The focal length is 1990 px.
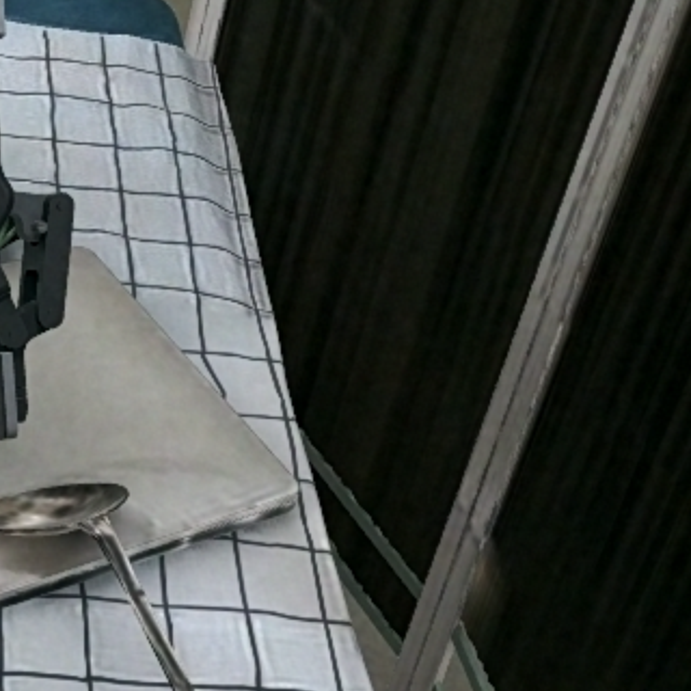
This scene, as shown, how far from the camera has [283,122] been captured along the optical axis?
1.650 metres

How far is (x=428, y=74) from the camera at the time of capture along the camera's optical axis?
1473 millimetres

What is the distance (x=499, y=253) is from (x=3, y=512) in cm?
60.5

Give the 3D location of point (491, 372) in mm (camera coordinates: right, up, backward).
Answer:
(106, -19, -1476)

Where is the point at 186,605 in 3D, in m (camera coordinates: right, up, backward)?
(-0.073, -0.120, -0.926)

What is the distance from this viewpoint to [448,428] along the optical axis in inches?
60.37

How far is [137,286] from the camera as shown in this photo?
1099 millimetres

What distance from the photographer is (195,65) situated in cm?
131.5

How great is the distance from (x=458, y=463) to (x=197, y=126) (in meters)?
0.401

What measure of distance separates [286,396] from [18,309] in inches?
9.25

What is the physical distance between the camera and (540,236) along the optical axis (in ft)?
4.594

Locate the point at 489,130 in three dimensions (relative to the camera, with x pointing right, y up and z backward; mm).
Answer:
(102, 154, -1426)

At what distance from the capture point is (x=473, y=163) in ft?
4.746

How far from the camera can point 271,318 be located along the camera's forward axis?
1.120 metres

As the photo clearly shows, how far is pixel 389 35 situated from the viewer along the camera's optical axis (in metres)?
1.506
